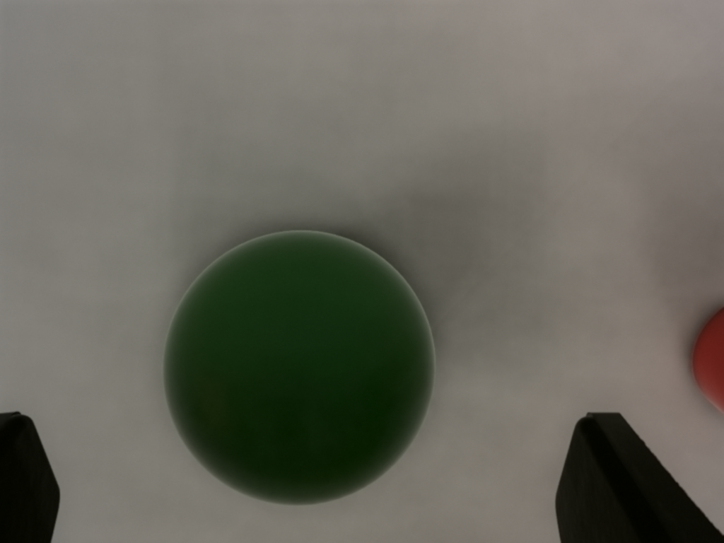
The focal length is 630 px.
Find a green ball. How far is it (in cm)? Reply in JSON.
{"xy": [281, 367], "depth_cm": 8.5}
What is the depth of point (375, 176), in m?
0.121
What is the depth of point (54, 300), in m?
0.128
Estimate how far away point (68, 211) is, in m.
0.123
